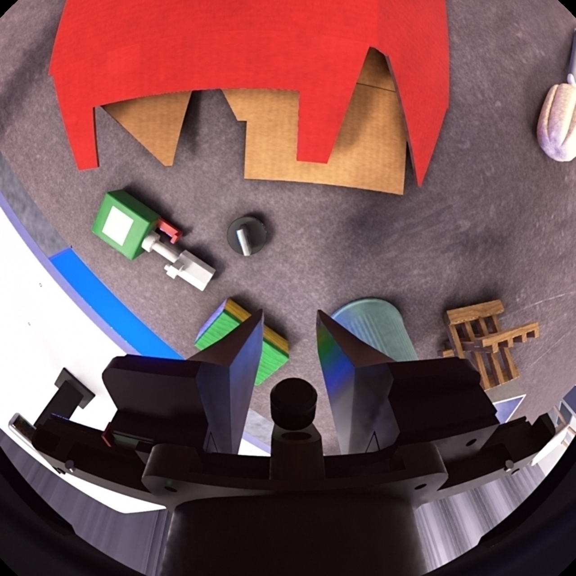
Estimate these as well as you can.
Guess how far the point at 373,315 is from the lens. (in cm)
21.8 cm
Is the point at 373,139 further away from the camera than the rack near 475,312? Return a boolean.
false
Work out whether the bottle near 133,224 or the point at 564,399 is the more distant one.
the point at 564,399
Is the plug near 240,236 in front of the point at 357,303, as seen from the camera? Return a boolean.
true
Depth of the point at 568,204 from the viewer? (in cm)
19.9 cm
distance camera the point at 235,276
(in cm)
22.6 cm
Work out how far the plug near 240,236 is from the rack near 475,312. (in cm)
24.1 cm
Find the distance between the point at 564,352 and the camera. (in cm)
30.7 cm
